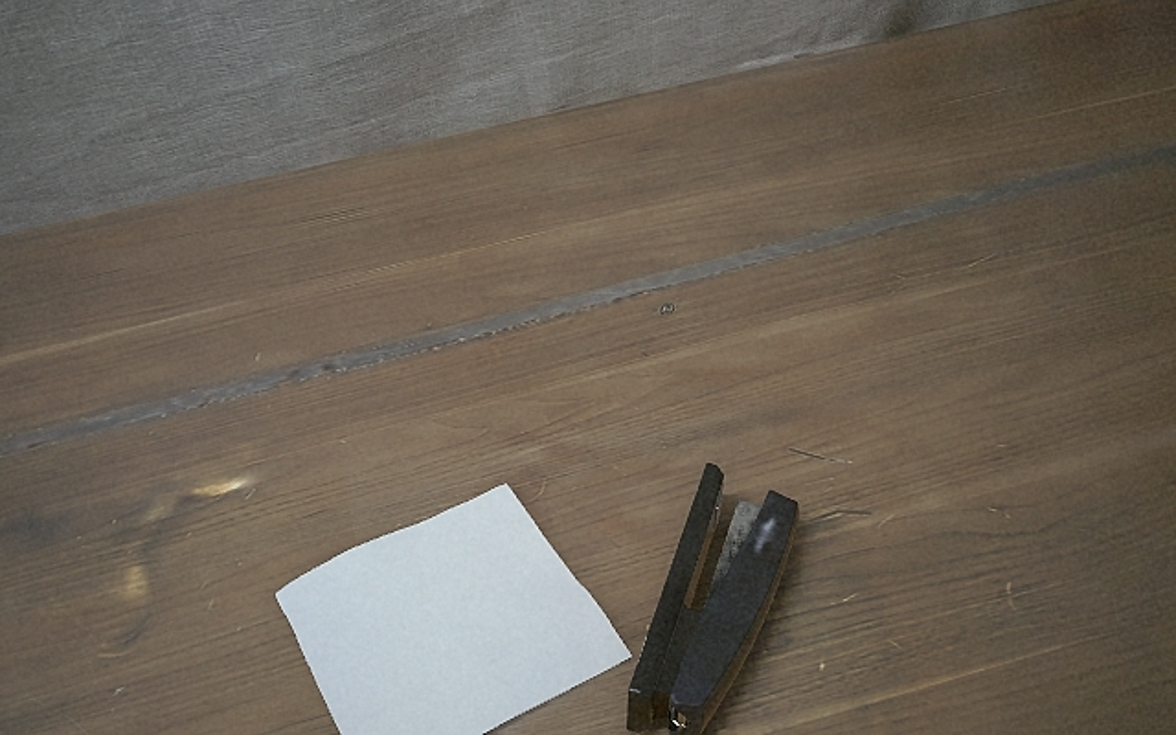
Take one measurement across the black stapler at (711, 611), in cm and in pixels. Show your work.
True size: about 5.4 cm
Edge pixels: (661, 594), (760, 628)
Size in pixels = sqrt((760 - 661)^2 + (628 - 594)^2) = 105 px
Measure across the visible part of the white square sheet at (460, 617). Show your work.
True size: about 14.8 cm
Edge pixels: (321, 690), (565, 564)
Size in pixels = sqrt((565 - 321)^2 + (690 - 564)^2) = 275 px
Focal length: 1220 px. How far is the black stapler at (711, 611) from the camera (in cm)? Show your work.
Distance from the camera = focal length * true size / size in pixels = 1220 * 5.4 / 105 = 62.7 cm
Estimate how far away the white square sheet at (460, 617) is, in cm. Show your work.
Distance from the camera = focal length * true size / size in pixels = 1220 * 14.8 / 275 = 65.7 cm
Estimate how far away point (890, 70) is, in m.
1.068
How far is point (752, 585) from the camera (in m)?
0.631
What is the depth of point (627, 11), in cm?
103.1
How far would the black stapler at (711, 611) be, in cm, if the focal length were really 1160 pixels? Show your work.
Distance from the camera = focal length * true size / size in pixels = 1160 * 5.4 / 105 = 59.7 cm
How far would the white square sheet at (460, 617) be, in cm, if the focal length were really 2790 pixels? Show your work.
Distance from the camera = focal length * true size / size in pixels = 2790 * 14.8 / 275 = 150.2 cm
